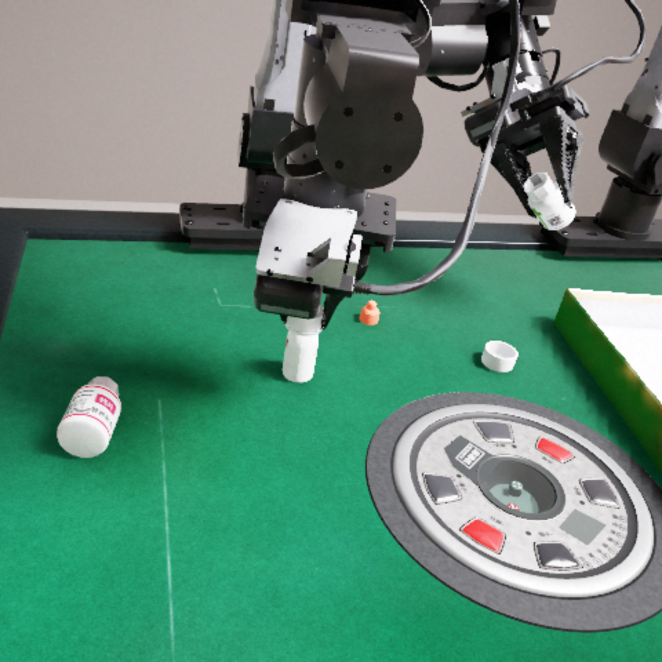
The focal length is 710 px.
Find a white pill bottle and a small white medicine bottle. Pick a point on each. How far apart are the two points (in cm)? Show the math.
White pill bottle: at (557, 218), depth ≈ 68.7 cm
Small white medicine bottle: at (84, 439), depth ≈ 49.5 cm
Difference across the image ≈ 44.1 cm
Depth difference = 68.7 - 49.5 = 19.2 cm
Straight-line distance = √(difference across the image² + depth difference²) = √(44.1² + 19.2²) = 48.1 cm
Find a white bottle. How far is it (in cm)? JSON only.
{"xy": [294, 367], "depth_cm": 60.2}
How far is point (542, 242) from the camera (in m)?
0.906
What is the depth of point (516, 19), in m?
0.467
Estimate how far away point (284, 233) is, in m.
0.439
